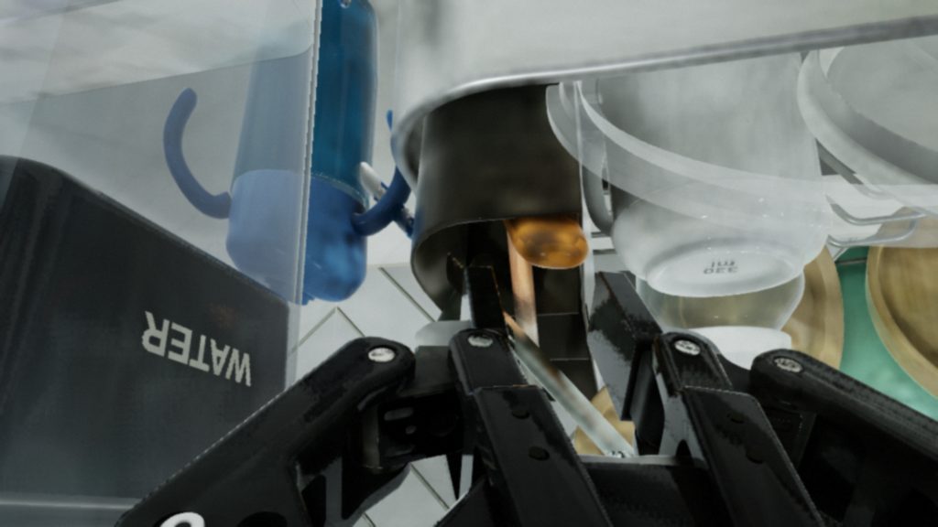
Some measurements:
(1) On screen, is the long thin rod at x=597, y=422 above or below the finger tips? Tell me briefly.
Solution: The long thin rod at x=597, y=422 appears below the finger tips in the image.
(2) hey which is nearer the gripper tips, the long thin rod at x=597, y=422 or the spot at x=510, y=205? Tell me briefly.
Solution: The spot at x=510, y=205 is closer.
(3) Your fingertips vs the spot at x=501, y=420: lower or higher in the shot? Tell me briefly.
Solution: In the shot, the fingertips appear higher than the spot at x=501, y=420.
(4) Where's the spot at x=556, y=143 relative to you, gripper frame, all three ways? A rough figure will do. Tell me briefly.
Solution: About 0.01 meters right, 0.04 meters up and 0.03 meters forward.
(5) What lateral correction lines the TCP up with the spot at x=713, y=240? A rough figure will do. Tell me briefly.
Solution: Looks like 0.07 meters right.
